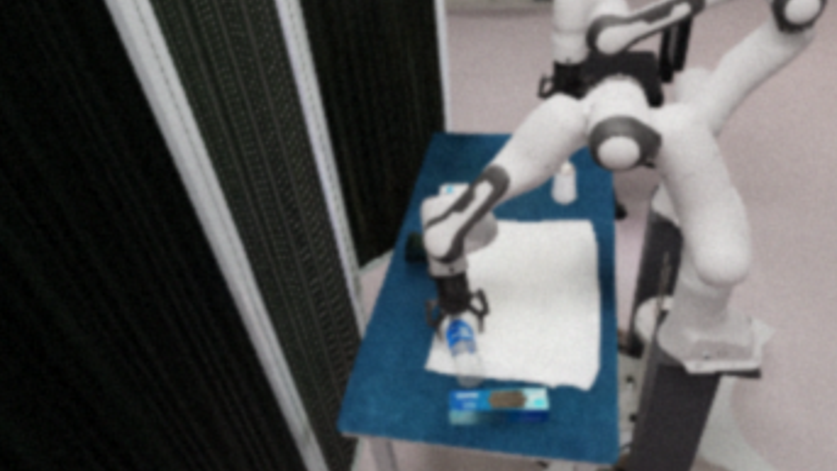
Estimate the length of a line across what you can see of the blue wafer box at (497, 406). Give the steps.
Actual size ≈ 20.9 cm
Edge pixels: (449, 408), (548, 404)
Apparent size = √((548 − 449)² + (408 − 404)²) = 99 px
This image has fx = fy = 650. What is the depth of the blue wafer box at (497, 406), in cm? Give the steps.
Depth = focal length × actual size / apparent size = 650 × 20.9 / 99 = 137.2 cm
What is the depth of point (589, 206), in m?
1.909
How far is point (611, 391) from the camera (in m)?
1.429
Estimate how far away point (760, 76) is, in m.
1.520
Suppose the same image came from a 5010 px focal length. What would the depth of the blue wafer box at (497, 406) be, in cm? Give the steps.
Depth = focal length × actual size / apparent size = 5010 × 20.9 / 99 = 1057.7 cm
